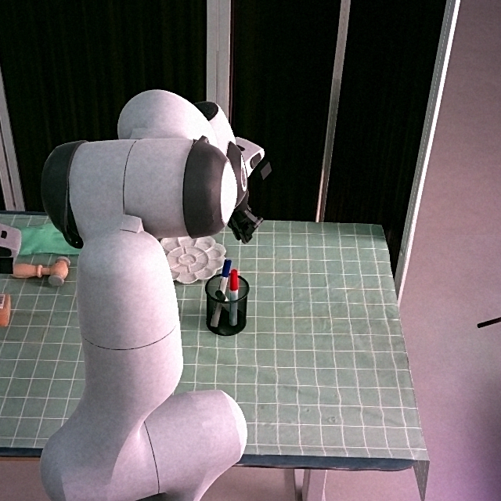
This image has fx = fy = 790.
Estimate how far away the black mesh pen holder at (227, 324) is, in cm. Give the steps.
Actual span ≈ 8.0 cm
Opposite edges: (206, 304), (246, 304)
Span in the image = 246 − 206 = 40 px
Distance from the camera = focal length × actual span ÷ span in the image = 790 × 8.0 ÷ 40 = 158.0 cm
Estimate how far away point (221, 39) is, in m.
1.799
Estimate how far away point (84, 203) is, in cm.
84.9
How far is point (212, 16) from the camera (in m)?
1.771
